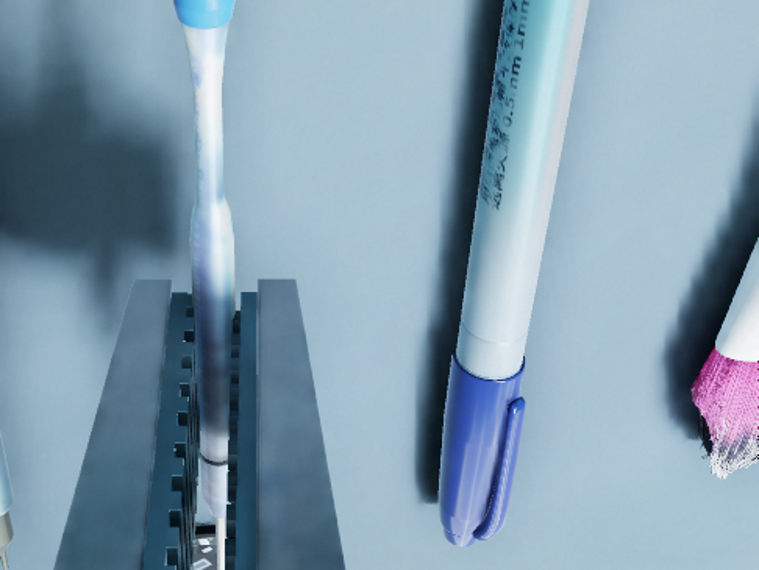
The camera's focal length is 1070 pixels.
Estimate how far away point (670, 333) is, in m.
0.169
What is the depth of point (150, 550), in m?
0.099
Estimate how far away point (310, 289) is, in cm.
16.4
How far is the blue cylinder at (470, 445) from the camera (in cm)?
16.7
